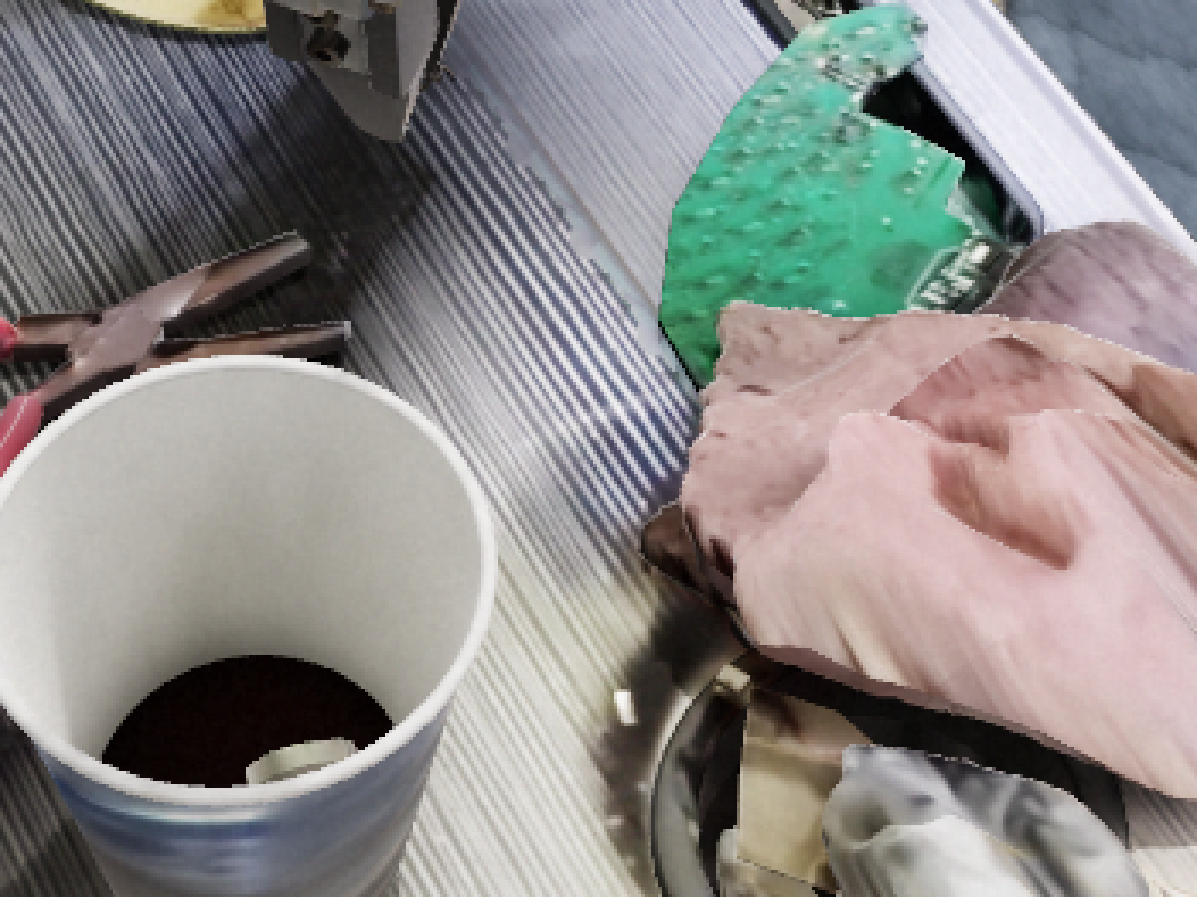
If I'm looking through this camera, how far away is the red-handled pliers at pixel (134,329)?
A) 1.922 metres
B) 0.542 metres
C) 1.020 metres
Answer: B
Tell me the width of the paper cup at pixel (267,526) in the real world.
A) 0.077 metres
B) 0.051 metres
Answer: A
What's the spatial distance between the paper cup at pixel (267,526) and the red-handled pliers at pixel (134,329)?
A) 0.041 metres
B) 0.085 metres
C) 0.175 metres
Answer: B
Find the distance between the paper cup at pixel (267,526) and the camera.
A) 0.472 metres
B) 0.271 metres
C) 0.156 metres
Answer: A
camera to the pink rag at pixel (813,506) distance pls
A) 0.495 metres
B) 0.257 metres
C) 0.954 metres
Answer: A
